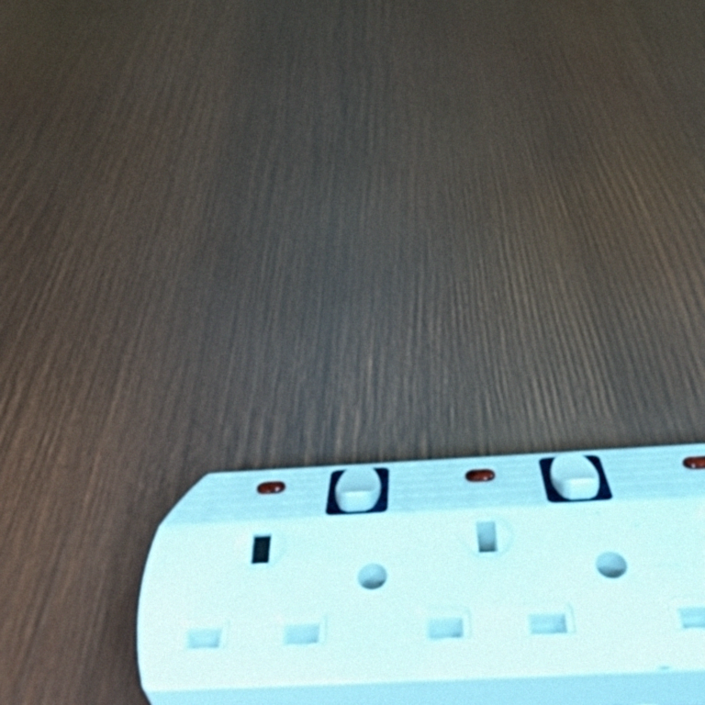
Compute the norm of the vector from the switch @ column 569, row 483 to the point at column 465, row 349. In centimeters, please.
8.3 centimetres.
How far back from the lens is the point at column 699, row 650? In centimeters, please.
19.3 centimetres.
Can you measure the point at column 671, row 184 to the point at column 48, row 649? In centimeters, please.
26.1 centimetres.
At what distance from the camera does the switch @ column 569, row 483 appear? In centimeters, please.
22.1 centimetres.
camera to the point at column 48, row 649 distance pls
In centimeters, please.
24.0 centimetres.
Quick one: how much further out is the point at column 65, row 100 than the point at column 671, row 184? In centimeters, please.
10.0 centimetres.
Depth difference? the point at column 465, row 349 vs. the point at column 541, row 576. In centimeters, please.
8.8 centimetres.
